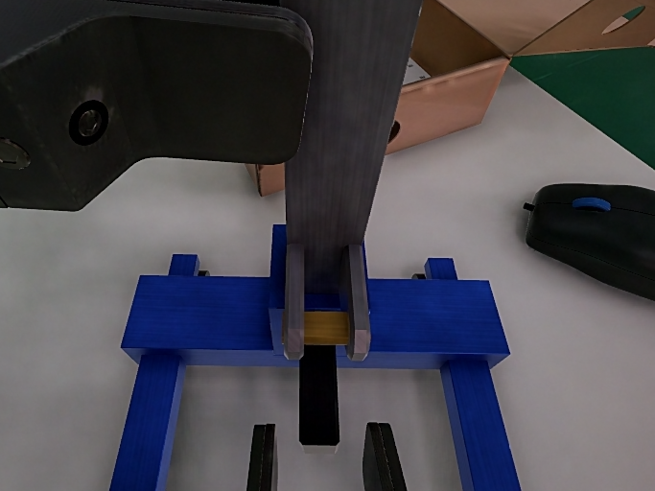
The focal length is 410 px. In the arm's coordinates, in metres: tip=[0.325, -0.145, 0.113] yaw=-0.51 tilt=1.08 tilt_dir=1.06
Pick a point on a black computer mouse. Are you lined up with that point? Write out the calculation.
Black computer mouse: pixel (650, 246)
Where the gripper would land if lowered straight down: (310, 471)
Offset right in the image: about 0.168 m
Offset up in the image: about 0.091 m
Image right, in the arm's axes = (cos(yaw), sin(yaw)) = (cos(-0.51), sin(-0.51)) = (0.873, -0.488)
Image up, in the arm's axes = (-sin(yaw), cos(yaw)) = (0.488, 0.873)
Move = offset right * image right + offset up * image up = 0.168 * (0.873, -0.488) + 0.091 * (0.488, 0.873) = (0.191, -0.003) m
Target = tip + move = (0.325, -0.145) + (0.191, -0.003) = (0.516, -0.148) m
Length of the move = sqrt(0.191^2 + (-0.003)^2) = 0.191 m
Lined up (within 0.02 m)? 0.191 >= 0.02, so no
